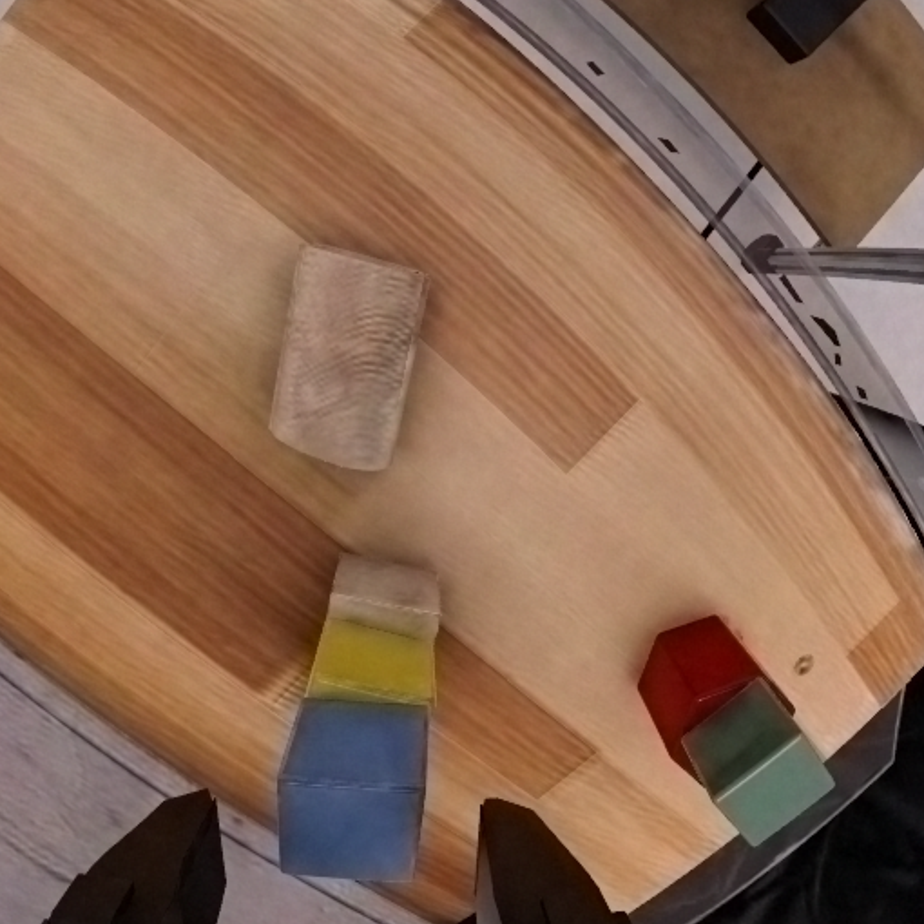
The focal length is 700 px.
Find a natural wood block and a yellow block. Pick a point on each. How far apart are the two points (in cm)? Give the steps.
Natural wood block: pixel (336, 399), depth ≈ 15.8 cm
Yellow block: pixel (361, 653), depth ≈ 16.5 cm
Gap across the image ≈ 6.0 cm
Depth gap = 16.5 − 15.8 = 0.7 cm
Straight-line distance = √(gap across the image² + depth gap²) = √(6.0² + 0.7²) = 6.0 cm
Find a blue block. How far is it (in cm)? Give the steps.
Pixel: (339, 765)
Opposite edges: (275, 785), (425, 794)
Size in the image = √((425 − 275)² + (794 − 785)²) = 150 px
Actual size ≈ 2.9 cm
Distance from the camera = focal length × actual size / size in the image = 700 × 2.9 / 150 = 13.5 cm
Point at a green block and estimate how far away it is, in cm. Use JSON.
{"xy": [761, 774], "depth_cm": 15.3}
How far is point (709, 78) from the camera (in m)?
0.43
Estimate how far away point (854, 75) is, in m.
0.41
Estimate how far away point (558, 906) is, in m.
0.10
